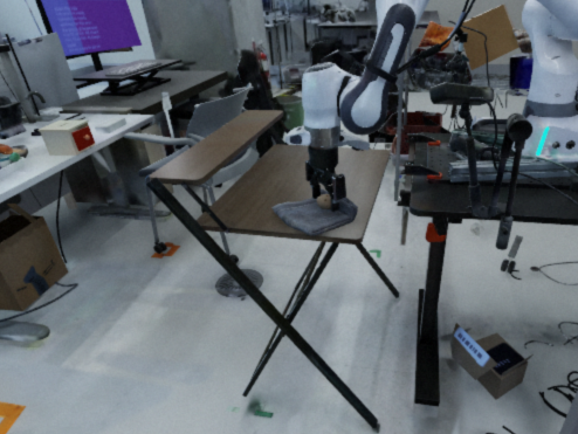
Measured from the camera, the grey towel at <307, 208> is 1.1 m away.
Point <118, 337> has a depth from the camera of 1.8 m.
Relative to point <132, 309>, point <387, 229> is further back by 0.4 m.
For point <126, 226> versus point <162, 188>, closer to the camera is point <162, 188>.
Taking depth into account, point <387, 229> and the grey towel at <307, 208> are 1.4 m apart.
